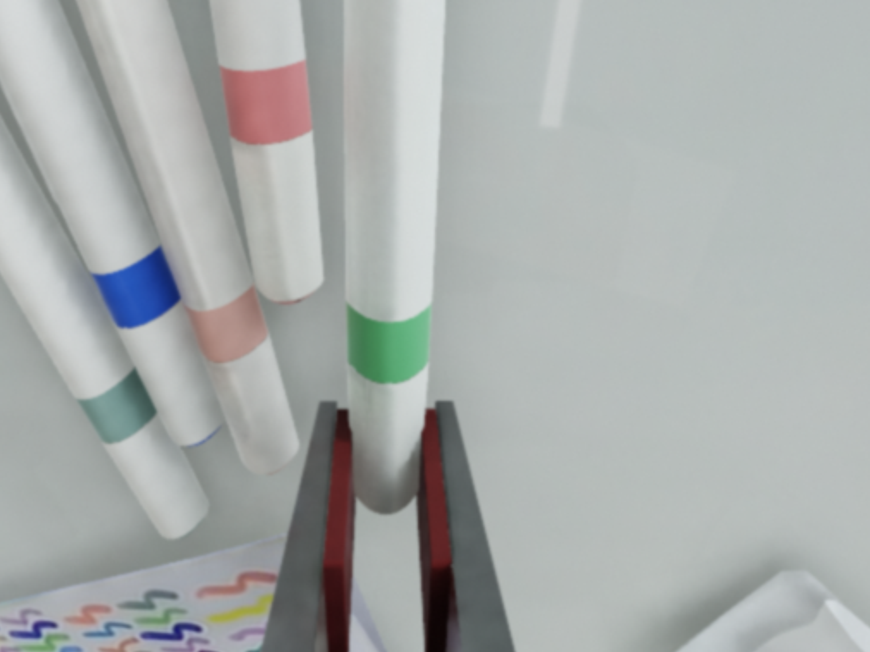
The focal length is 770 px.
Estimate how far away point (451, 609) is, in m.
0.111
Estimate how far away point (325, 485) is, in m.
0.124
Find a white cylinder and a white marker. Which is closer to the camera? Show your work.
White cylinder: pixel (176, 482), depth ≈ 16.9 cm
White marker: pixel (408, 24), depth ≈ 9.8 cm
Depths: 9.8 < 16.9
Closer to the camera: white marker
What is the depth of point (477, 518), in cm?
11.7
